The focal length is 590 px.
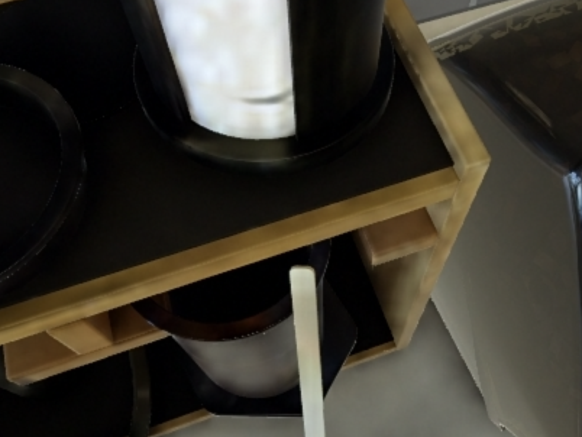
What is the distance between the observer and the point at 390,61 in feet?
0.57

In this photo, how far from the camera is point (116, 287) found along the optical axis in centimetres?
15.8

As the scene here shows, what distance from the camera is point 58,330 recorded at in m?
0.17

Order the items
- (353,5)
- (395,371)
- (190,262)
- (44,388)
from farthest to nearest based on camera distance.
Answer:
(395,371) > (44,388) > (190,262) > (353,5)

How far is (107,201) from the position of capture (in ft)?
0.55

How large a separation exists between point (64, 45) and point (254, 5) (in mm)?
95

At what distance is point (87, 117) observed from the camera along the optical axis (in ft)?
0.59

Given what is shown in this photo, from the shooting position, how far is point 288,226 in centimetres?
16.3

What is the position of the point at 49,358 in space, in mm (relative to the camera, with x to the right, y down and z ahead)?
(-75, 44, 187)

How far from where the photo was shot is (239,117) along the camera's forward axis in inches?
6.13

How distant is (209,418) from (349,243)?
0.13 metres

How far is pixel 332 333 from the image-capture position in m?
0.31

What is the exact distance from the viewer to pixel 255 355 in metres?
0.21

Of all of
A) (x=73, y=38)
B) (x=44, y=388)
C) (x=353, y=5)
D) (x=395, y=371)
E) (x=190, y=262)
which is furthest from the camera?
(x=395, y=371)

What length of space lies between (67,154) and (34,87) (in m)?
0.03

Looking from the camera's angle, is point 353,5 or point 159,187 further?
point 159,187

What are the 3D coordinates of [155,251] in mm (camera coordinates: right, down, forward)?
(-36, 9, 160)

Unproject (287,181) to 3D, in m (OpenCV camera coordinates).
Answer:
(-0.001, -0.010, 0.168)

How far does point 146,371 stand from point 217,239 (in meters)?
0.18

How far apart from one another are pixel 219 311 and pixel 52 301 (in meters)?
0.16

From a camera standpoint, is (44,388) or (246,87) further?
(44,388)

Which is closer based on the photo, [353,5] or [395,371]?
[353,5]

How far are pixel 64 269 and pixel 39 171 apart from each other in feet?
0.10
